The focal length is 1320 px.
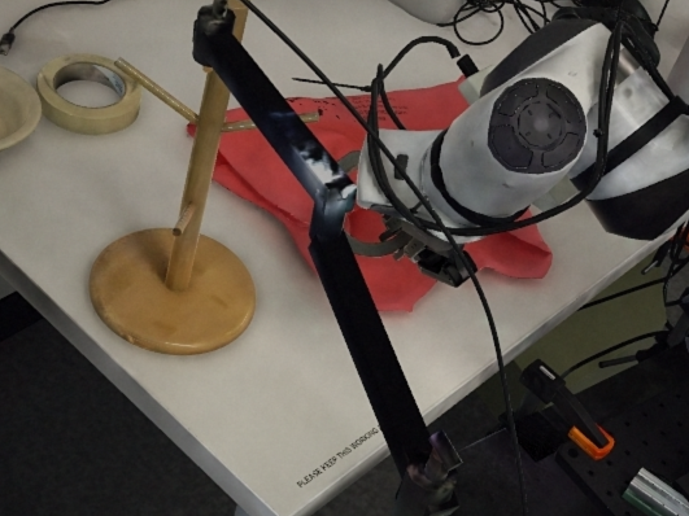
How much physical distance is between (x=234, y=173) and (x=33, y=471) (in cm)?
77.9

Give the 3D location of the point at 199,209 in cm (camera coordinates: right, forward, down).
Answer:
(-13.4, 121.3, -4.5)

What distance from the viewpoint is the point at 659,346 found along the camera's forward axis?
145.2 cm

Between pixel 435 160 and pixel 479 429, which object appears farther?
pixel 479 429

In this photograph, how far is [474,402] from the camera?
7.541 feet

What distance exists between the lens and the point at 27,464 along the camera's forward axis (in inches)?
78.54

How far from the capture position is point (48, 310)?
1272 millimetres

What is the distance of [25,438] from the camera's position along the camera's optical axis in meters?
2.027

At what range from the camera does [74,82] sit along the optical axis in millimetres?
1501

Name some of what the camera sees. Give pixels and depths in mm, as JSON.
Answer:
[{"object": "beige masking tape roll", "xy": [81, 64], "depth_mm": 1490}, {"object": "wooden mug tree", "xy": [191, 307], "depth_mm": 1276}]

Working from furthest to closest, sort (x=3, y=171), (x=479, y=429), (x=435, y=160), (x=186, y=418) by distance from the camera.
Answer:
(x=479, y=429), (x=3, y=171), (x=186, y=418), (x=435, y=160)

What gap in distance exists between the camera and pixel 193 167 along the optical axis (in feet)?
3.872

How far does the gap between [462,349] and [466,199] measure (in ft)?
1.263

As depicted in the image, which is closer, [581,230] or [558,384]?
[558,384]

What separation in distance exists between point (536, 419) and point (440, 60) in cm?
59.5

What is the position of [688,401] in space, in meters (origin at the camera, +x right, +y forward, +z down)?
(0.344, 1.323, 0.144)

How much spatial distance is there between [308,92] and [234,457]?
56.0cm

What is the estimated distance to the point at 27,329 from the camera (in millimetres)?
2182
